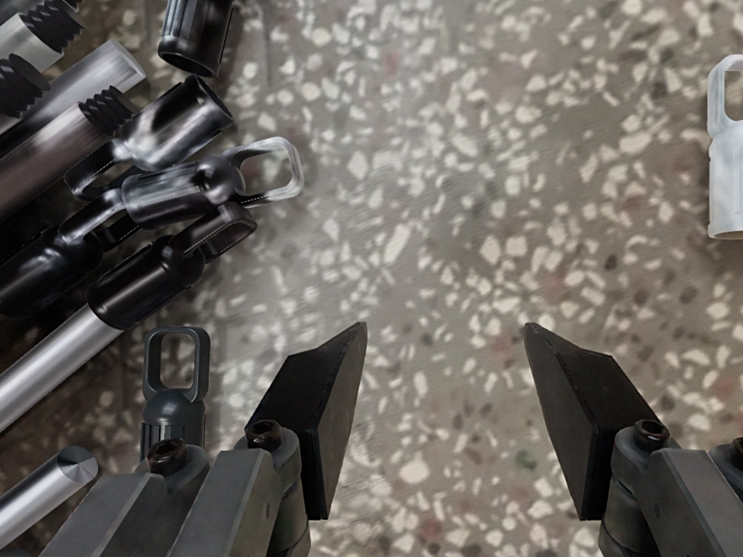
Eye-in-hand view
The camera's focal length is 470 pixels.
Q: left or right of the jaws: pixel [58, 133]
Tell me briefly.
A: Left!
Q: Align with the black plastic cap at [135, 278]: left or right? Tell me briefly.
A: Left, I think.
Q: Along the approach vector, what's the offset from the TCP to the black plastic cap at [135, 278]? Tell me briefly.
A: Approximately 8.1 cm.
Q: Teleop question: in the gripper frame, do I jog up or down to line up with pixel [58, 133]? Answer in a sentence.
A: In the gripper's frame, the vertical direction toward pixel [58, 133] is up.
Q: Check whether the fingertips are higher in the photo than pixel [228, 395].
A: Yes.
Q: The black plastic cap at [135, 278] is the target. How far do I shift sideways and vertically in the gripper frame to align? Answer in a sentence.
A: The gripper should go 14.3 cm to the left and 1.2 cm down.
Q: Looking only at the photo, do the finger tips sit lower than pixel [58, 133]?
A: Yes.
